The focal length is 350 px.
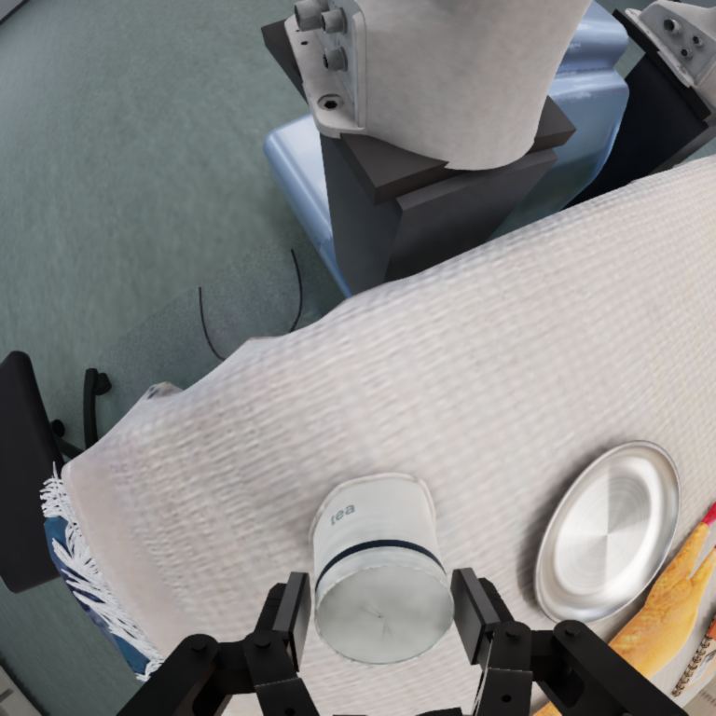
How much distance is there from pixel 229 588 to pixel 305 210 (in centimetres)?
67.3

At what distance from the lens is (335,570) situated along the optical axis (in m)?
0.109

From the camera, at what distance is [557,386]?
19.1 centimetres

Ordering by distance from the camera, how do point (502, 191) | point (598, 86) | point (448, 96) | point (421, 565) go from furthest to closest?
1. point (598, 86)
2. point (502, 191)
3. point (448, 96)
4. point (421, 565)

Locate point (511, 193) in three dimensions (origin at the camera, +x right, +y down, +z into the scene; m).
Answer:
(0.126, -0.135, 0.249)

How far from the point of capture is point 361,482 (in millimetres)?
182

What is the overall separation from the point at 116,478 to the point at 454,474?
0.695ft

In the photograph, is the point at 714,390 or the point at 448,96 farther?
the point at 714,390

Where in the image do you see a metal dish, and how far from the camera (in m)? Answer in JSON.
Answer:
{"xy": [632, 524], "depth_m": 0.181}

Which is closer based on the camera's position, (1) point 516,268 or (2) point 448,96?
(2) point 448,96

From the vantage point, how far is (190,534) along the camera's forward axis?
18.0 cm

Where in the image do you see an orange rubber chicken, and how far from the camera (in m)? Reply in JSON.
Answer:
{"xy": [658, 612], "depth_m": 0.146}

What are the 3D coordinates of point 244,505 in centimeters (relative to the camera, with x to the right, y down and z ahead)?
(-6.5, 8.5, 18.3)

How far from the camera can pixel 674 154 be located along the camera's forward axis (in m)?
0.310

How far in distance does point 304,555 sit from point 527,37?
0.286m

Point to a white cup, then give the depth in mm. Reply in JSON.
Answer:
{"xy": [375, 552], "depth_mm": 111}

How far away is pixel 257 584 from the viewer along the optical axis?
0.178m

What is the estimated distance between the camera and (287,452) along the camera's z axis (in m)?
0.186

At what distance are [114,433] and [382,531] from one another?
18.6cm

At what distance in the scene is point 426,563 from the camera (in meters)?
0.108
